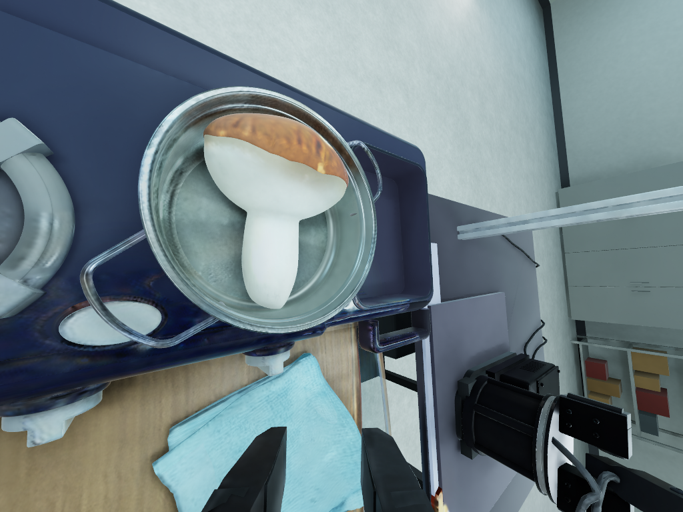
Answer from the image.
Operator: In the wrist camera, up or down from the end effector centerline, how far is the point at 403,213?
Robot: Moving 15.2 centimeters up aligns it.
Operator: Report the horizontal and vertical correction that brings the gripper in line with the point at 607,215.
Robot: Approximately 28.2 centimeters right and 14.8 centimeters up.
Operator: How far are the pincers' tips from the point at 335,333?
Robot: approx 11.0 centimeters
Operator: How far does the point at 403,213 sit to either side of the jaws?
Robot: Maybe 7.5 centimeters right.
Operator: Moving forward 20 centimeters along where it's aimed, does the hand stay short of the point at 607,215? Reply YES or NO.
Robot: NO
